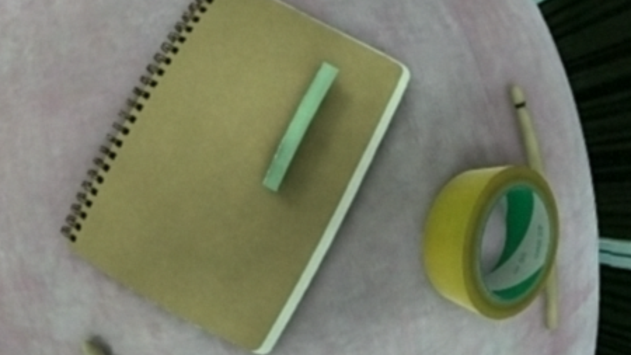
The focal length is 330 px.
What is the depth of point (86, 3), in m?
0.202
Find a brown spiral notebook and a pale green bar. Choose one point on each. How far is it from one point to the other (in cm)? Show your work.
Brown spiral notebook: at (213, 260), depth ≈ 18.8 cm
Pale green bar: at (295, 138), depth ≈ 17.7 cm
Gap in the image plane ≈ 8.5 cm
Depth gap = 18.8 - 17.7 = 1.1 cm
Straight-line distance = sqrt(gap in the image plane^2 + depth gap^2) = sqrt(8.5^2 + 1.1^2) = 8.6 cm
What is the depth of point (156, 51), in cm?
20.5
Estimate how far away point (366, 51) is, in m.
0.206
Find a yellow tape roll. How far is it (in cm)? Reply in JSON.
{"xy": [449, 213], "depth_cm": 19.3}
